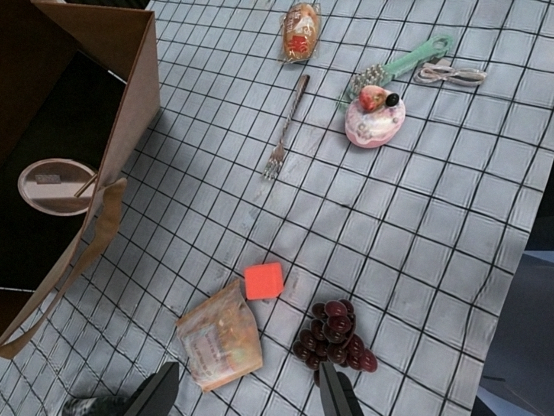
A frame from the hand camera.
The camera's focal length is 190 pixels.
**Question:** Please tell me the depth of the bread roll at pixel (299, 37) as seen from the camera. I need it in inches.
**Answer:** 10.8 inches

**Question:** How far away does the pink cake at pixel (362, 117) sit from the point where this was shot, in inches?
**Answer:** 9.0 inches

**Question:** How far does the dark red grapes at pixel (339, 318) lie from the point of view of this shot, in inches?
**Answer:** 7.6 inches

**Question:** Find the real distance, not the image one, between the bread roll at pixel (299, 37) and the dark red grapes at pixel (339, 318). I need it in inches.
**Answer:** 14.5 inches

